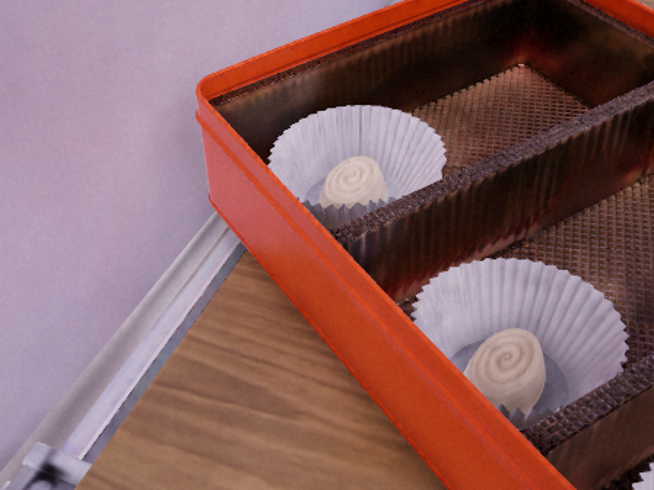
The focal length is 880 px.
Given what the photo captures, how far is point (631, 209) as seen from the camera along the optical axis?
1.288ft

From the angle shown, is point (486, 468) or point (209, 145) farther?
point (209, 145)

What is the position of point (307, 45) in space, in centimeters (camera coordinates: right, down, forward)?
(-0.9, -9.1, 40.0)

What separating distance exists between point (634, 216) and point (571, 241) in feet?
0.109

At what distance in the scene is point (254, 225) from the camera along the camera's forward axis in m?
0.366

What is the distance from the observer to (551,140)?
355 millimetres

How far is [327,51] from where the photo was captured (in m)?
0.410

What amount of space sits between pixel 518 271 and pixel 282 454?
0.361 feet

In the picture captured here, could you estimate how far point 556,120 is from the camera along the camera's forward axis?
1.450 ft

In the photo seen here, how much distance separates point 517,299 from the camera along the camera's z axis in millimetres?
336

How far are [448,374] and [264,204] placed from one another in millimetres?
116

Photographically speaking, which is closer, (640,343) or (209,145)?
(640,343)

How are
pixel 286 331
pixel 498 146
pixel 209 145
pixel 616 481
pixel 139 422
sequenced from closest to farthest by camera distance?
pixel 616 481 → pixel 139 422 → pixel 286 331 → pixel 209 145 → pixel 498 146

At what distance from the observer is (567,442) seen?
257mm

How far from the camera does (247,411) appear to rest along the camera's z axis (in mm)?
325

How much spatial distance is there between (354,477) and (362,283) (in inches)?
2.71

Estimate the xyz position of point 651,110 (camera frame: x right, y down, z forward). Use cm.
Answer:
(13.7, -5.7, 37.9)
